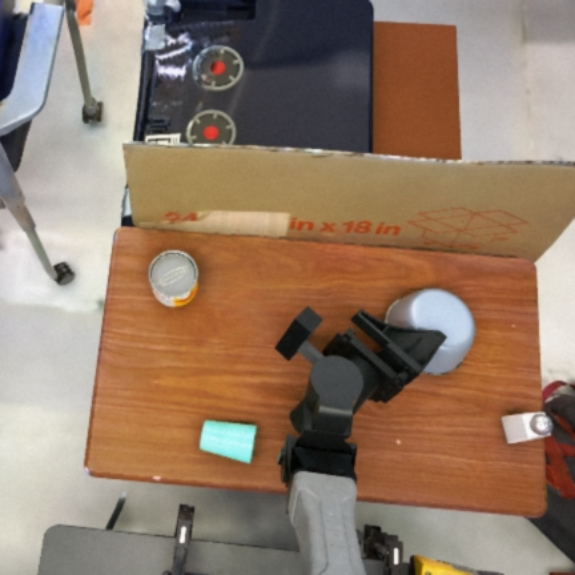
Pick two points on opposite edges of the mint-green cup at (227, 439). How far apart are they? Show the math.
True span ≈ 6.8 cm
Edge pixels: (201, 435), (254, 444)
Span in the image = √((254 − 201)² + (444 − 435)²) = 54 px
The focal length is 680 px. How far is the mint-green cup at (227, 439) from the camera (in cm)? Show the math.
Distance = focal length × true span / span in the image = 680 × 6.8 / 54 = 85.6 cm
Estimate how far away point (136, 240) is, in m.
0.97
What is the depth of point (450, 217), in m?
0.94
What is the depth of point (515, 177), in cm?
85.4
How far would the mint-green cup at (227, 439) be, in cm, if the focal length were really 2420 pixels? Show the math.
Distance = focal length × true span / span in the image = 2420 × 6.8 / 54 = 304.7 cm
